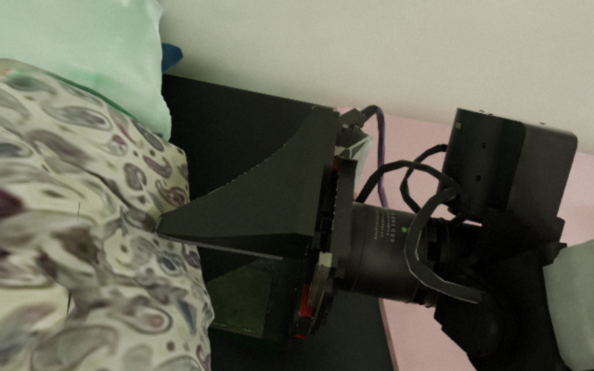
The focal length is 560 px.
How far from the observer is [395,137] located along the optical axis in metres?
0.606

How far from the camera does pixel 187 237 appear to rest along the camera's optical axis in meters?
0.289

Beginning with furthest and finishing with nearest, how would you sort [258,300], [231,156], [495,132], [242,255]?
1. [231,156]
2. [242,255]
3. [258,300]
4. [495,132]

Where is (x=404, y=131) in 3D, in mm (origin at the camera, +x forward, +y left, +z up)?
(618, -118, 60)

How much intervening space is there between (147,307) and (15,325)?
62mm

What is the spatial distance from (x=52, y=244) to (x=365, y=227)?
172 millimetres

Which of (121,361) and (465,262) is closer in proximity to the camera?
(121,361)

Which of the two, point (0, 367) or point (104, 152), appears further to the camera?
point (104, 152)

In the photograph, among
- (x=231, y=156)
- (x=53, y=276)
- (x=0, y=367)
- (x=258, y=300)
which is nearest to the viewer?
(x=0, y=367)

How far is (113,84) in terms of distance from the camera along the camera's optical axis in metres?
0.404

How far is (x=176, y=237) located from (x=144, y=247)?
2.0 cm

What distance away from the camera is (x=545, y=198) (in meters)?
0.308

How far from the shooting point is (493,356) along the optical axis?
0.268 meters

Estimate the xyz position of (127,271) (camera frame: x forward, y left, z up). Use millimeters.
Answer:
(276, 84, -42)

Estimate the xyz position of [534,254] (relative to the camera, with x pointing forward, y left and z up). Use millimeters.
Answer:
(259, -110, -32)

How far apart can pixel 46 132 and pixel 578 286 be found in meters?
0.272

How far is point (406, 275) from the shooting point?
13.03 inches

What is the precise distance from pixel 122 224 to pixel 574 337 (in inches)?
8.63

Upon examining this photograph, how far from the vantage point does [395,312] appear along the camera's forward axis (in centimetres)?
46.0

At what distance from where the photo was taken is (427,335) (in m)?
0.455

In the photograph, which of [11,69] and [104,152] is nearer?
[104,152]

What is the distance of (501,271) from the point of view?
27.8cm

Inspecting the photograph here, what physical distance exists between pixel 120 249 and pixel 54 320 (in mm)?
61
